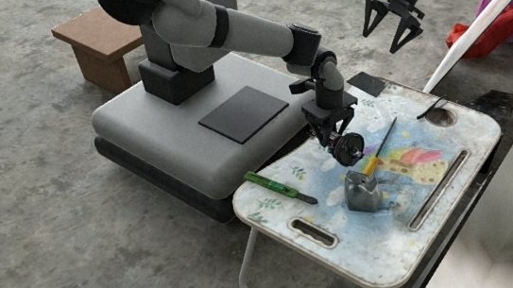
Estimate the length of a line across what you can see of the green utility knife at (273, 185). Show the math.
Actual size ≈ 17.3 cm
Endpoints: (245, 174), (318, 203)
Size in the image = √((318 - 245)² + (203 - 174)²) = 79 px
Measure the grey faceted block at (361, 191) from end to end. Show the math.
Actual size ≈ 8.3 cm
Endpoints: (343, 189), (383, 194)
Size in the image = √((383 - 343)² + (194 - 189)²) = 40 px
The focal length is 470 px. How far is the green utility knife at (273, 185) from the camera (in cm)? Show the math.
Distance from the camera = focal length × actual size / size in the image = 470 × 17.3 / 79 = 102.9 cm
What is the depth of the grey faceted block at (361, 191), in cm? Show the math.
Distance from the camera = focal length × actual size / size in the image = 470 × 8.3 / 40 = 97.5 cm
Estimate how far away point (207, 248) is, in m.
1.203
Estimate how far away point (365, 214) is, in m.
0.953
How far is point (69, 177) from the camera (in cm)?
137.4
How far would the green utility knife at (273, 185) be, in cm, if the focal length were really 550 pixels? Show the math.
Distance from the camera = focal length × actual size / size in the image = 550 × 17.3 / 79 = 120.4 cm
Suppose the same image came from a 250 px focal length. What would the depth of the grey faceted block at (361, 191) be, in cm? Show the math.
Distance from the camera = focal length × actual size / size in the image = 250 × 8.3 / 40 = 51.9 cm
